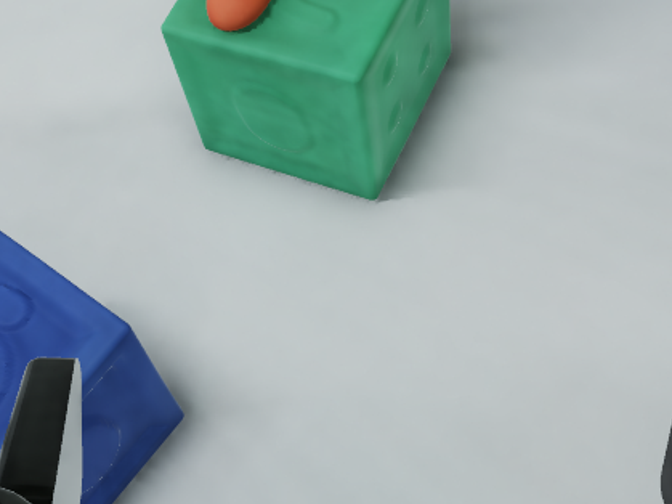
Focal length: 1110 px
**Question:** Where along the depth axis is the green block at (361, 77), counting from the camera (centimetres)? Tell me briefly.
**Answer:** Seen from the camera, the green block at (361, 77) lies at a depth of 26.0 cm.

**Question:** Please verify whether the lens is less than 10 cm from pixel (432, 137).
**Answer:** no

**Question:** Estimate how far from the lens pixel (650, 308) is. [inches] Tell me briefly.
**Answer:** From the viewpoint of this photo, pixel (650, 308) is 11.1 in away.

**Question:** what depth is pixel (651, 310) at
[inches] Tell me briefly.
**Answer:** The estimated depth of pixel (651, 310) from the camera is 11.1 in.

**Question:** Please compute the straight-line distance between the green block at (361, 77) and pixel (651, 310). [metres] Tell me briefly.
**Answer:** The real-world distance between the green block at (361, 77) and pixel (651, 310) is approximately 0.092 m.

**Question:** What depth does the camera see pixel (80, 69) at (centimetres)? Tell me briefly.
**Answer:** The depth of pixel (80, 69) is 34.3 cm.

